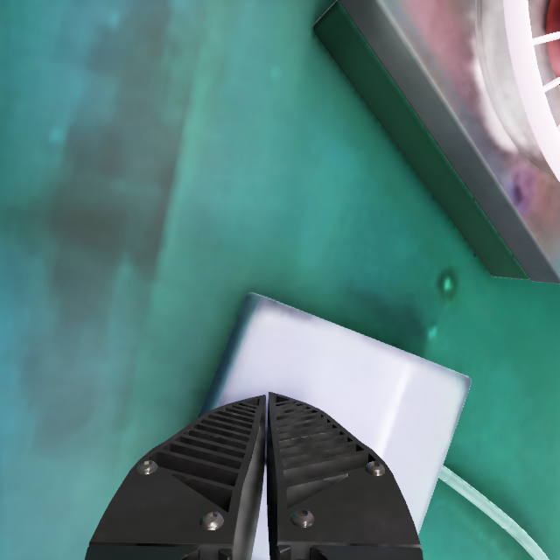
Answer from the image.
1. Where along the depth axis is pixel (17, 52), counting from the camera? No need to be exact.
11 cm
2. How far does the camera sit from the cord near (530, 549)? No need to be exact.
18 cm
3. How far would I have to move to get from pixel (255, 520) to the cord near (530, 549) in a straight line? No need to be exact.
15 cm
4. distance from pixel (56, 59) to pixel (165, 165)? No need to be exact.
4 cm
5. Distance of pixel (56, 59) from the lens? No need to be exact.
12 cm
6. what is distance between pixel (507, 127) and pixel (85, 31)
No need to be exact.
13 cm
